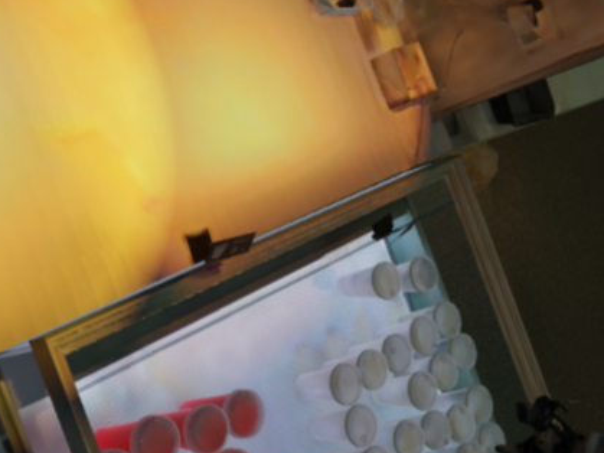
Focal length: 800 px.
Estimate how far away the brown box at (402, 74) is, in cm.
179.6
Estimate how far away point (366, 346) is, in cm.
192.0
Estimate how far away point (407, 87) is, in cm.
175.0
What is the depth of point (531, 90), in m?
2.152
